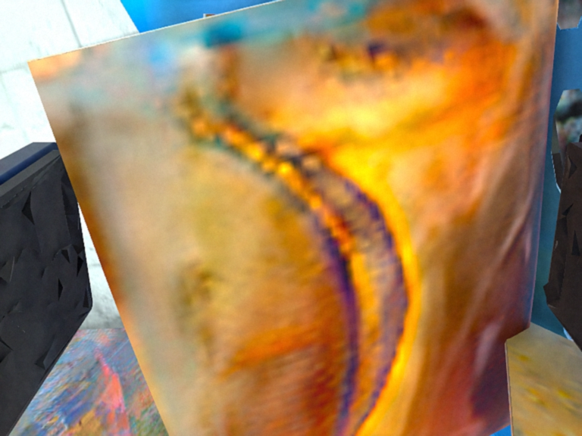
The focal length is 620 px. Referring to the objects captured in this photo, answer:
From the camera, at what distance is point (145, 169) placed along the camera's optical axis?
71 mm

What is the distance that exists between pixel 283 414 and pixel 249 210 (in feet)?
0.123

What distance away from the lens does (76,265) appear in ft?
0.293

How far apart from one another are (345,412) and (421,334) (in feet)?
0.059

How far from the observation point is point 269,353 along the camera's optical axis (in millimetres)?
91

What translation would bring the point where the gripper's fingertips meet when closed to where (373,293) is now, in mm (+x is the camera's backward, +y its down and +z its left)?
(0, 10, -8)

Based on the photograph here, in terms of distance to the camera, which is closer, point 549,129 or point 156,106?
point 156,106

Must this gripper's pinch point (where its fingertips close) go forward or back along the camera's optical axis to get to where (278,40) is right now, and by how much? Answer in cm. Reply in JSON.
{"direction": "back", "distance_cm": 2.0}

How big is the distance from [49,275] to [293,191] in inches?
1.30

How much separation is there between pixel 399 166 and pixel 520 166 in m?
0.024

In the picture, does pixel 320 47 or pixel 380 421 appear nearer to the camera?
pixel 320 47

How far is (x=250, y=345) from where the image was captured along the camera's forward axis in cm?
9.0

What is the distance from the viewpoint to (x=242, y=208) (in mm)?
78

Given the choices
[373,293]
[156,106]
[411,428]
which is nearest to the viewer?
[156,106]

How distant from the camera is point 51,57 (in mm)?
62

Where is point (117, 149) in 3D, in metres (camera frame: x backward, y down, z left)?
(-0.069, -0.008, 0.019)

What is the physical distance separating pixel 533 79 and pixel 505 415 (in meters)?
0.073

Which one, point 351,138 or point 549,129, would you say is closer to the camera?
point 351,138

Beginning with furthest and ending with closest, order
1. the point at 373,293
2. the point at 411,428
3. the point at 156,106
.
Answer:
the point at 411,428
the point at 373,293
the point at 156,106

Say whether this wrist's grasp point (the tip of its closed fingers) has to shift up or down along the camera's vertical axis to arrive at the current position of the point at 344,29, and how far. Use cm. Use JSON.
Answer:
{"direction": "up", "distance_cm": 2.4}

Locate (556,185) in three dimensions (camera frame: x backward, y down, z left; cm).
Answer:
(-11.1, -0.6, -4.8)

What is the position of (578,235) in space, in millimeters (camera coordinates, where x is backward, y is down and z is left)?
(-82, 2, -38)

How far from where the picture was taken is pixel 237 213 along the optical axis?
0.078 m

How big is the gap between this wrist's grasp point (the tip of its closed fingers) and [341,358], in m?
0.021

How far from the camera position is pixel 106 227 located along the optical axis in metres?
0.073

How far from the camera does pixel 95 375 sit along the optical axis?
154.0 centimetres

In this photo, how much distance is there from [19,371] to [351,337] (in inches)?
1.82
